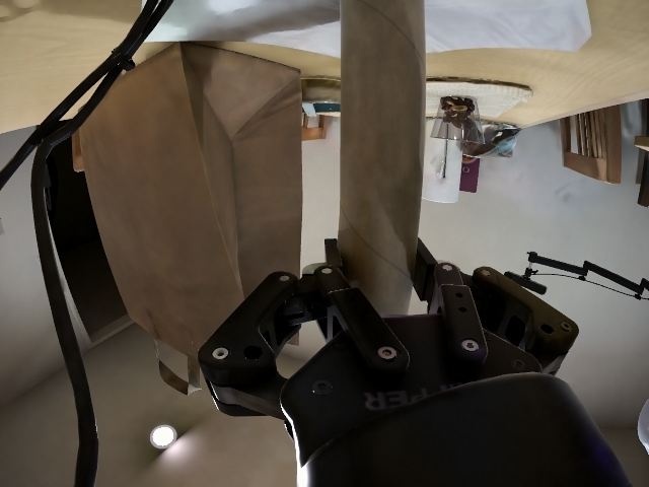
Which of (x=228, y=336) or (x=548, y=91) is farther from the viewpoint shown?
(x=548, y=91)

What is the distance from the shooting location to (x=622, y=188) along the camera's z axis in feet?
2.54

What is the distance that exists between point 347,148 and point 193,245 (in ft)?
0.59

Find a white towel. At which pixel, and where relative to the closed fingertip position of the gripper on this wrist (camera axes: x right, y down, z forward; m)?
[495, 95], offset (0.207, -0.209, 0.142)

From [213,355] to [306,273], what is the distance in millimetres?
65

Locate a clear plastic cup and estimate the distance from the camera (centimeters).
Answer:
[447,124], 36.0 centimeters

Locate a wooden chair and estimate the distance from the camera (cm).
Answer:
(591, 165), 57.2 cm

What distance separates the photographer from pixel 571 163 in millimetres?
719

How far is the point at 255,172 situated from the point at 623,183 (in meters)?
1.48

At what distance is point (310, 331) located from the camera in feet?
6.23

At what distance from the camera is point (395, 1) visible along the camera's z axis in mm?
89

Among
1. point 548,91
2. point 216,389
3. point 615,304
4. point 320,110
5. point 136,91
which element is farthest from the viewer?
point 615,304

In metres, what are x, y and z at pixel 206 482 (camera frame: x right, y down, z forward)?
(-0.631, 1.276, 1.081)

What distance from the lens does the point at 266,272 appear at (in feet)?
1.15

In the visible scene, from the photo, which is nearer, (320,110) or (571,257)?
(320,110)

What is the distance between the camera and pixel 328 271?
0.406ft

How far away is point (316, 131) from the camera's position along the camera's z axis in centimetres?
128.5

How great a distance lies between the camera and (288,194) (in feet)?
1.07

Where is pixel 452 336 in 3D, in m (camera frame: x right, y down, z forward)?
(0.038, 0.028, 0.078)

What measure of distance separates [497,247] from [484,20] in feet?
4.20
